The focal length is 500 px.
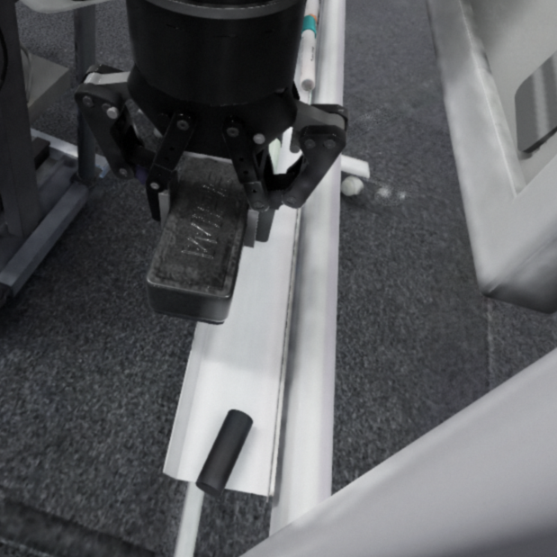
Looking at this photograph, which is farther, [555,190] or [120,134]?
[120,134]

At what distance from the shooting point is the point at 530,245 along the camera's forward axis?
11.3 centimetres

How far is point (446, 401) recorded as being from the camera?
1.31m

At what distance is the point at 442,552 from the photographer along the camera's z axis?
11.6cm

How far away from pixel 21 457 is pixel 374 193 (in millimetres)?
1310

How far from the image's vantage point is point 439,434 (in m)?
0.11

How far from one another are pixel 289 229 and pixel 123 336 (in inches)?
33.31

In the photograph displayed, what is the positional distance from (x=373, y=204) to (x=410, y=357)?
571 millimetres

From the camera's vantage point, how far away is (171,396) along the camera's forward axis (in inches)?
43.70

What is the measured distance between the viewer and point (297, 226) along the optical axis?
0.43 m

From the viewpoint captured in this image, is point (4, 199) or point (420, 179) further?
point (420, 179)

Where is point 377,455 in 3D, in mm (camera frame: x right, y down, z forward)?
(229, 412, 1167)

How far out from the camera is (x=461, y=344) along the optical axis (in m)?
1.44

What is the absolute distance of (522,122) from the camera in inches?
5.20

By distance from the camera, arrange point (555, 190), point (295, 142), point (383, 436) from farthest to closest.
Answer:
point (383, 436), point (295, 142), point (555, 190)

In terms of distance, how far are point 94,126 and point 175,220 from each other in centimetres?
7.0

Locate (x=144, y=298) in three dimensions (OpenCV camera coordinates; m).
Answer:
(-0.335, 0.049, 1.239)

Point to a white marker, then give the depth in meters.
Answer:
(308,85), 0.546 meters
